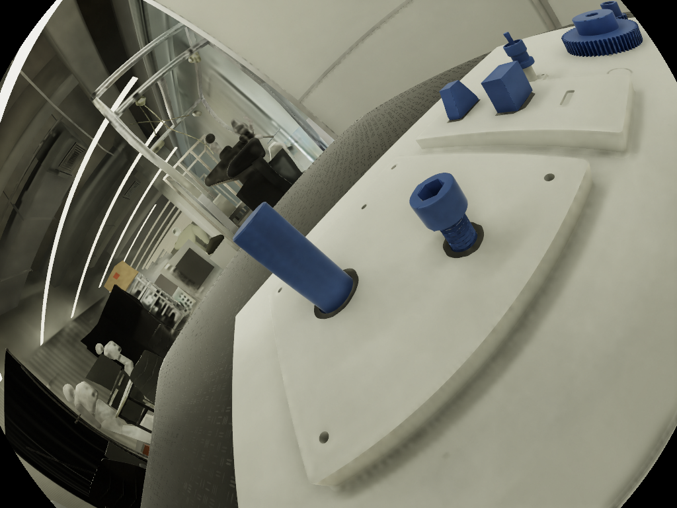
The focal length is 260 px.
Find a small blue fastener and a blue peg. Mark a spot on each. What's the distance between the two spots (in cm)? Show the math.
Small blue fastener: pixel (434, 207), depth ≈ 5.4 cm
Blue peg: pixel (305, 274), depth ≈ 8.0 cm
Gap across the image ≈ 3.5 cm
Depth gap = 8.0 − 5.4 = 2.6 cm
Total distance = √(gap across the image² + depth gap²) = √(3.5² + 2.6²) = 4.4 cm
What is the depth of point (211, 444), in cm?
10.9
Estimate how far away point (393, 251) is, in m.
0.086
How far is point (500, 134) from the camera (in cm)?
8.5
